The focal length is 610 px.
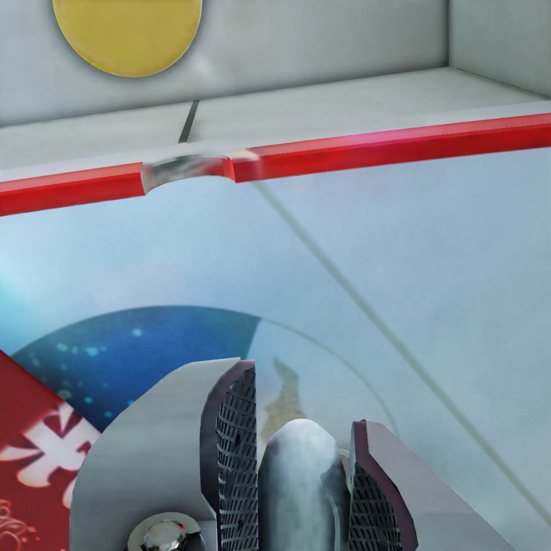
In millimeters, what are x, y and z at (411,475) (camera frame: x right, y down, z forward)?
(23, 34, 105)

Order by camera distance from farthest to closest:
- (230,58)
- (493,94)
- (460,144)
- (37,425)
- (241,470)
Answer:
(37,425) > (230,58) > (493,94) > (460,144) > (241,470)

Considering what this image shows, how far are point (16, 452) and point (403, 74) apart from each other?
0.243m

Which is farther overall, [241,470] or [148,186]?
[148,186]

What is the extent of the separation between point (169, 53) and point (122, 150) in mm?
60

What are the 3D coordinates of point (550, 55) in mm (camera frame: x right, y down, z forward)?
(74, -59, 165)

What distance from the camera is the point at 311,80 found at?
0.762 feet

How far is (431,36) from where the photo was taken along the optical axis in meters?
0.229

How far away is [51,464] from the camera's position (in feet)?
0.973

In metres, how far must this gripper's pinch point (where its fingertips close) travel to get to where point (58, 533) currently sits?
0.235

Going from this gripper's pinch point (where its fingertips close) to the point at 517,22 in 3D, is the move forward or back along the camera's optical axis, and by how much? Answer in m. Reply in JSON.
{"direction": "forward", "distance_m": 0.047}

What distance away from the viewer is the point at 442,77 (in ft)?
0.706

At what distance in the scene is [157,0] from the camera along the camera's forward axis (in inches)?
7.92

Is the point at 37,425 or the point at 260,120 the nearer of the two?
the point at 260,120

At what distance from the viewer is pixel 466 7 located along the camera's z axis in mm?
211

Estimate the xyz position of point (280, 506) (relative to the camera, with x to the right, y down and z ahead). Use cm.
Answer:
(0.1, 4.4, 11.6)

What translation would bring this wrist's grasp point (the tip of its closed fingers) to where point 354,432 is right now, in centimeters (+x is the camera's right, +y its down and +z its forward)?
(1.0, -0.5, -1.5)

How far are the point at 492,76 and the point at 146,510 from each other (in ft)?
0.574

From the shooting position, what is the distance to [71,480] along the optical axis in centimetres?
30.0

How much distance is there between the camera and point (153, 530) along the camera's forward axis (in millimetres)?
74

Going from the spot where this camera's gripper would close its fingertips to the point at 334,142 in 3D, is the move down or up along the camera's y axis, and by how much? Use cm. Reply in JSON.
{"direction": "up", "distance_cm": 6.5}

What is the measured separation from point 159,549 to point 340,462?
0.055 m

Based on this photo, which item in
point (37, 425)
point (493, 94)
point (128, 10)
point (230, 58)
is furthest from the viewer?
point (37, 425)

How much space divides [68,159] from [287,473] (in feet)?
0.335

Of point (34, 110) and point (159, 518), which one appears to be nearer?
point (159, 518)

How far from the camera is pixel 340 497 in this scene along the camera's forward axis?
0.116 meters

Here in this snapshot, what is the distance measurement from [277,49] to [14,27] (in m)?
0.093
